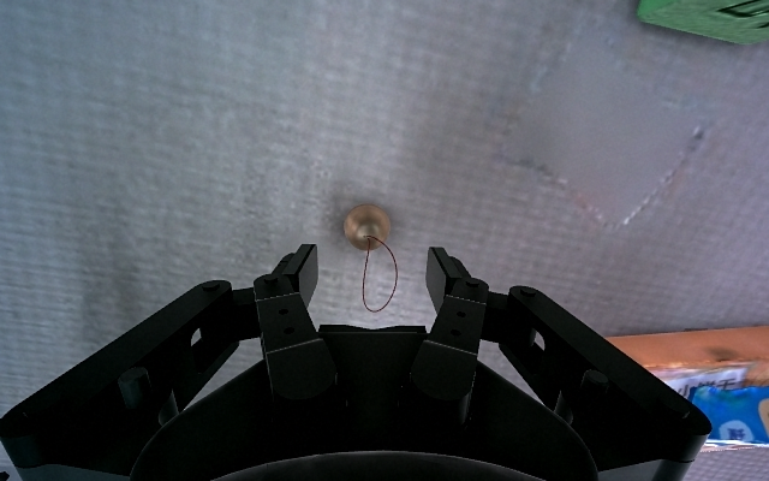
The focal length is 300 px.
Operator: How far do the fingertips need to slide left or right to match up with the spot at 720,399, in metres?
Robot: Right: 0.247 m
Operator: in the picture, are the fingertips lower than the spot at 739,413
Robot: No
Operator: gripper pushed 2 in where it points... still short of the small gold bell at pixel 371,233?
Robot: No
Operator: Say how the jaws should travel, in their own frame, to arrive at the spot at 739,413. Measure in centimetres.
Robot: Right: 26.0 cm, down: 12.5 cm, forward: 1.1 cm
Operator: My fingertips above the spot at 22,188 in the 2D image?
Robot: No
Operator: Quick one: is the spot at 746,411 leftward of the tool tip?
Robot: No
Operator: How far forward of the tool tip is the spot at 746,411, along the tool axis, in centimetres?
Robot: 1.1 cm
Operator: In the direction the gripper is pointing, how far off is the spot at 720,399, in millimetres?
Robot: 16 mm
